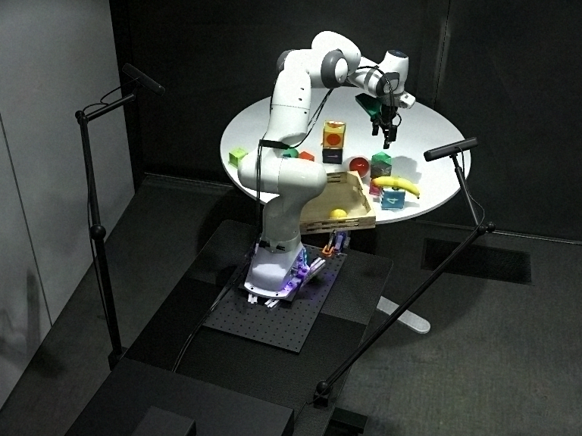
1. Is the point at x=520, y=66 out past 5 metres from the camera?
No.
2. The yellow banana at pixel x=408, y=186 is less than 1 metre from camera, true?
No.
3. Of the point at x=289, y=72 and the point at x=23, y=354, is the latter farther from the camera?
Yes.
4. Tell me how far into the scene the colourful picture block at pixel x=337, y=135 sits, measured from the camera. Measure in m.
About 2.94 metres.
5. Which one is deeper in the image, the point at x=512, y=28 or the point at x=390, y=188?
The point at x=512, y=28.
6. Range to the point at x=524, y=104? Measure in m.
About 3.43 metres.
